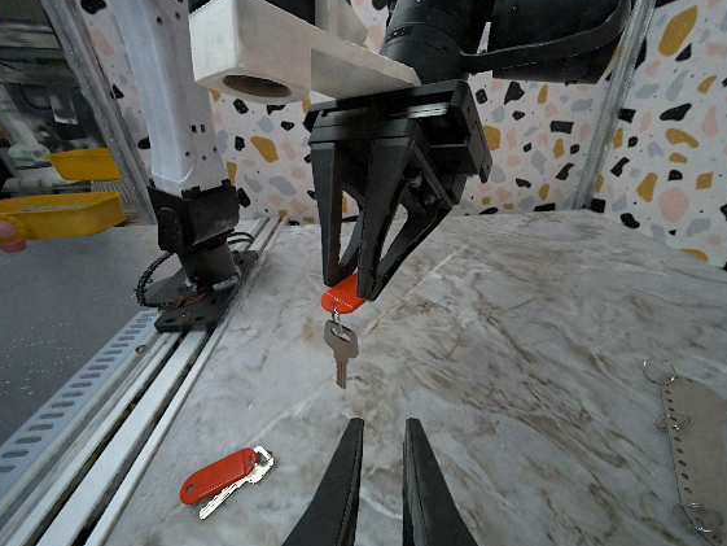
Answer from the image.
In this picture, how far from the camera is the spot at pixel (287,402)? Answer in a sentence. Relative to the camera, the spot at pixel (287,402) sits at a depth of 267 millimetres.
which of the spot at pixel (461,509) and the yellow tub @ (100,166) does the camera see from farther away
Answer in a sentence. Of the spot at pixel (461,509) and the yellow tub @ (100,166), the one sitting further away is the yellow tub @ (100,166).
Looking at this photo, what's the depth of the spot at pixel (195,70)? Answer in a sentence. Measured from the camera, the spot at pixel (195,70) is 104 millimetres away.
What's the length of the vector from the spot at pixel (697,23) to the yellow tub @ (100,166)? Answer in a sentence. The direct distance between the spot at pixel (697,23) and the yellow tub @ (100,166) works out to 1257 millimetres.
